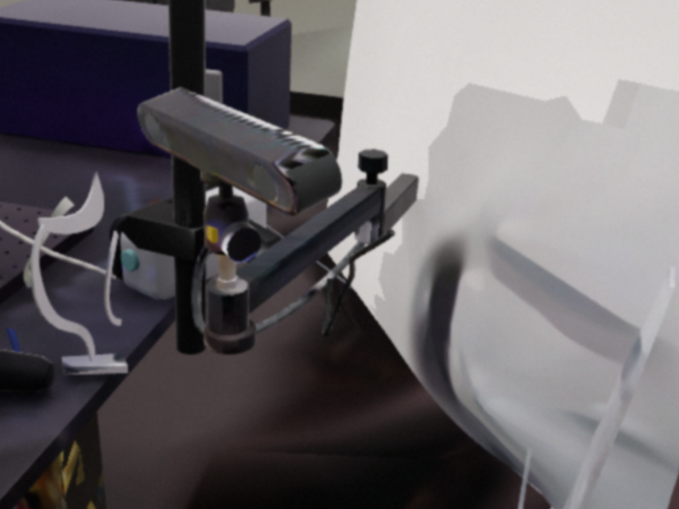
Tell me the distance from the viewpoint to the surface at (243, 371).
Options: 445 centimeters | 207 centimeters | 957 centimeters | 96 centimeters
207 centimeters
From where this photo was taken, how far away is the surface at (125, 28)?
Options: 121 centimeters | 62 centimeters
121 centimeters
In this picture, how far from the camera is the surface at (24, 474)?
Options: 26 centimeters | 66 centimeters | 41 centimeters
66 centimeters
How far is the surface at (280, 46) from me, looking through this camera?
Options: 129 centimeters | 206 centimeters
129 centimeters
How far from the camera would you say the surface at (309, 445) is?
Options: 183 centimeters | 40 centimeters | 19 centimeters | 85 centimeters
183 centimeters
